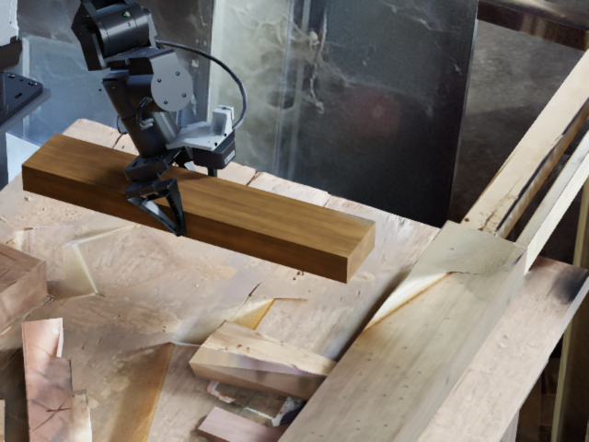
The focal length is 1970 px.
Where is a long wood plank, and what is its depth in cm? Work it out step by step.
Pixel: (458, 318)
Endpoints: (410, 268), (492, 331)
Size in the image = sqrt((492 - 410)^2 + (331 - 268)^2) = 103 px
Real size ≈ 12.6 cm
Distance from the camera = focal length * real size / size in the image = 1970 * 12.6 / 103 = 241.0 cm
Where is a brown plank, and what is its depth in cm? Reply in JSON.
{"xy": [249, 225], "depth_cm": 236.3}
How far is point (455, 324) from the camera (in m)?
2.337
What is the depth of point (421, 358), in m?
2.285
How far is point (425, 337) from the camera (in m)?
2.316
